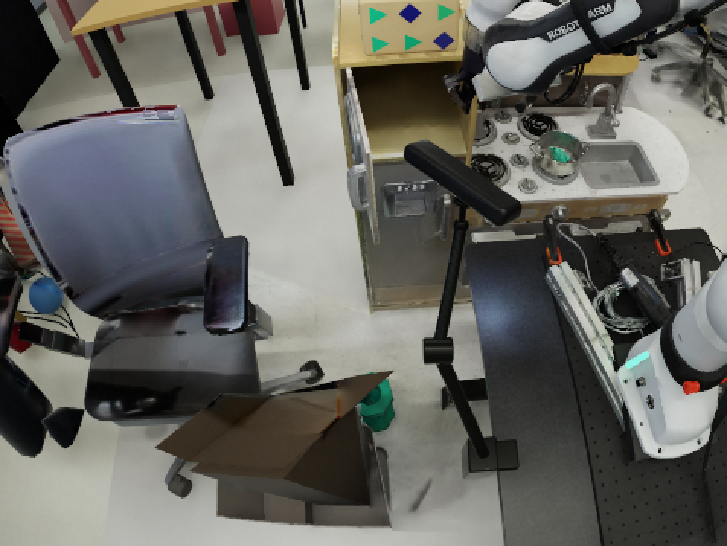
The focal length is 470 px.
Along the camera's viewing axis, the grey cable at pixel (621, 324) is 0.779m out.
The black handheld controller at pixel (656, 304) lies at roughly 0.752m from the camera.
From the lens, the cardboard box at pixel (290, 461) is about 0.894m away.
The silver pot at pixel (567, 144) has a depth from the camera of 1.198m.
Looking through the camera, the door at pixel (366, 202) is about 0.847m away.
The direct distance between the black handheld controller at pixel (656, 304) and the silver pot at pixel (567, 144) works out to 0.613m.
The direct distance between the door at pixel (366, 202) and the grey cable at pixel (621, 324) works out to 0.525m.
